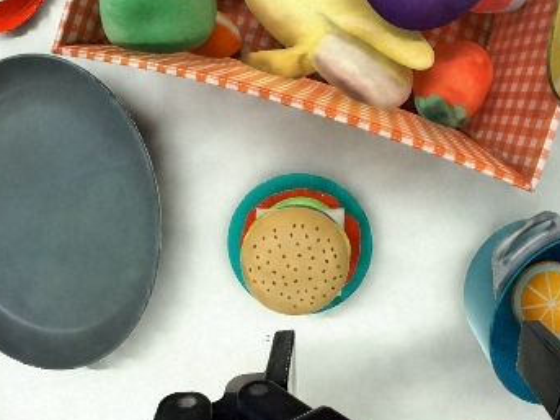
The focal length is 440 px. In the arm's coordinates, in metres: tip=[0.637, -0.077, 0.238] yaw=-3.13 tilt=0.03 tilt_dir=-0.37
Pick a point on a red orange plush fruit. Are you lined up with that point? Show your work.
Red orange plush fruit: at (466, 82)
Spot straight below the gripper: (376, 246)
Gap right in the image ≈ 0.045 m
Gap up in the image ≈ 0.107 m
Image right, in the arm's axes = (cos(yaw), sin(yaw)) = (cos(-3.13), sin(-3.13)) = (-1.000, -0.012)
Image up, in the arm's axes = (-sin(yaw), cos(yaw)) = (0.012, -1.000)
Move = gap right * image right + gap up * image up = 0.045 * (-1.000, -0.012) + 0.107 * (0.012, -1.000) = (-0.044, -0.108) m
Target = tip + move = (0.637, -0.077) + (-0.044, -0.108) = (0.593, -0.185) m
Distance to move = sqrt((-0.044)^2 + (-0.108)^2) = 0.117 m
Lined up (within 0.02 m)? 0.117 >= 0.02, so no
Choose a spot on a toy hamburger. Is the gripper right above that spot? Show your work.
Toy hamburger: at (288, 242)
Spot straight below the gripper: (376, 246)
Gap right in the image ≈ -0.055 m
Gap up in the image ≈ 0.020 m
Image right, in the arm's axes = (cos(yaw), sin(yaw)) = (cos(-3.13), sin(-3.13)) = (-1.000, -0.012)
Image up, in the arm's axes = (-sin(yaw), cos(yaw)) = (0.012, -1.000)
Move = gap right * image right + gap up * image up = -0.055 * (-1.000, -0.012) + 0.020 * (0.012, -1.000) = (0.055, -0.019) m
Target = tip + move = (0.637, -0.077) + (0.055, -0.019) = (0.692, -0.096) m
Distance to move = sqrt(0.055^2 + (-0.019)^2) = 0.058 m
Lined up (within 0.02 m)? 0.058 >= 0.02, so no
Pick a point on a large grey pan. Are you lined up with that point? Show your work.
Large grey pan: at (26, 149)
Spot straight below the gripper: (376, 246)
Gap right in the image ≈ -0.271 m
Gap up in the image ≈ 0.092 m
Image right, in the arm's axes = (cos(yaw), sin(yaw)) = (cos(-3.13), sin(-3.13)) = (-1.000, -0.012)
Image up, in the arm's axes = (-sin(yaw), cos(yaw)) = (0.012, -1.000)
Move = gap right * image right + gap up * image up = -0.271 * (-1.000, -0.012) + 0.092 * (0.012, -1.000) = (0.272, -0.089) m
Target = tip + move = (0.637, -0.077) + (0.272, -0.089) = (0.909, -0.166) m
Distance to move = sqrt(0.272^2 + (-0.089)^2) = 0.286 m
Lined up (within 0.02 m)? 0.286 >= 0.02, so no
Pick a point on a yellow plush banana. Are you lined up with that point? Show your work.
Yellow plush banana: at (327, 30)
Spot straight below the gripper: (376, 246)
Gap right in the image ≈ -0.029 m
Gap up in the image ≈ 0.136 m
Image right, in the arm's axes = (cos(yaw), sin(yaw)) = (cos(-3.13), sin(-3.13)) = (-1.000, -0.012)
Image up, in the arm's axes = (-sin(yaw), cos(yaw)) = (0.012, -1.000)
Move = gap right * image right + gap up * image up = -0.029 * (-1.000, -0.012) + 0.136 * (0.012, -1.000) = (0.031, -0.136) m
Target = tip + move = (0.637, -0.077) + (0.031, -0.136) = (0.668, -0.213) m
Distance to move = sqrt(0.031^2 + (-0.136)^2) = 0.139 m
Lined up (within 0.02 m)? 0.139 >= 0.02, so no
